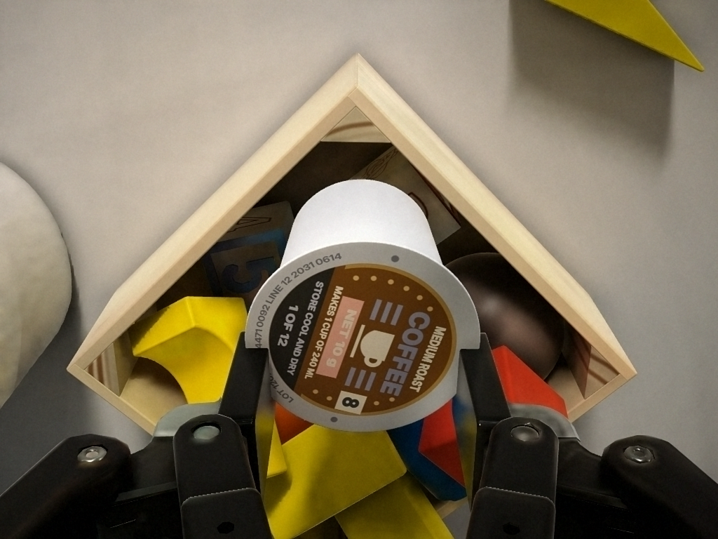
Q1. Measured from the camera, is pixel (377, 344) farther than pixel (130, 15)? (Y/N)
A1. N

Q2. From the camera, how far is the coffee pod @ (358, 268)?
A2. ~0.164 meters

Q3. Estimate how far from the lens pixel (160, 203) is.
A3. ~0.307 meters

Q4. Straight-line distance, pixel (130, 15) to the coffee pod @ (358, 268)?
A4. ~0.164 meters

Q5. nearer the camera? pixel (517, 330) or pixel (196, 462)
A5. Pixel (196, 462)

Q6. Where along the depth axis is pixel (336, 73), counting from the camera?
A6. ~0.281 meters

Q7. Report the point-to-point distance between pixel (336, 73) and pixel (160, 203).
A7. ~0.083 meters

